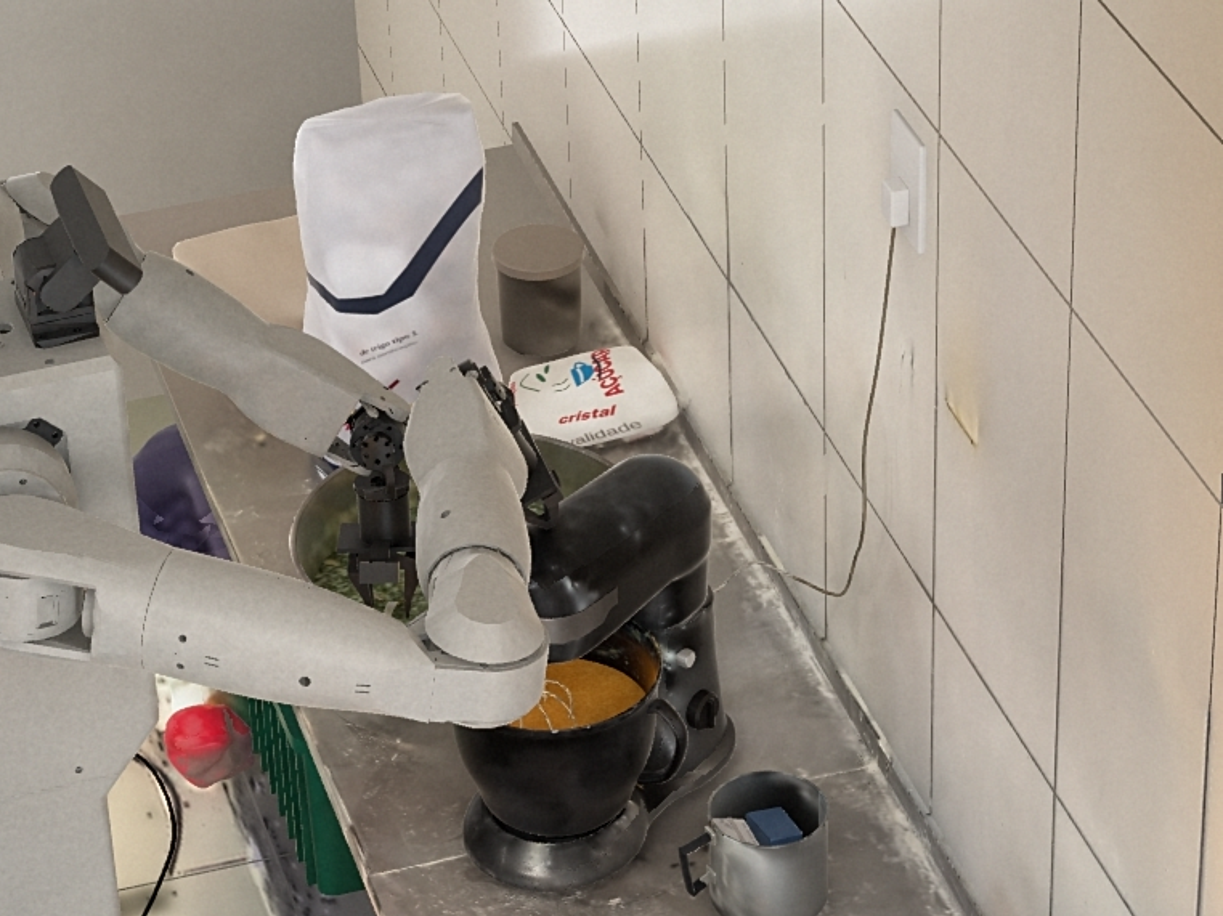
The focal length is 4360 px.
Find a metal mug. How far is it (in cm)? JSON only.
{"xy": [771, 889], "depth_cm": 441.8}
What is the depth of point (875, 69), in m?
4.232
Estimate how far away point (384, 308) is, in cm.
496.5
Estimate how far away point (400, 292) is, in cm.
495.4
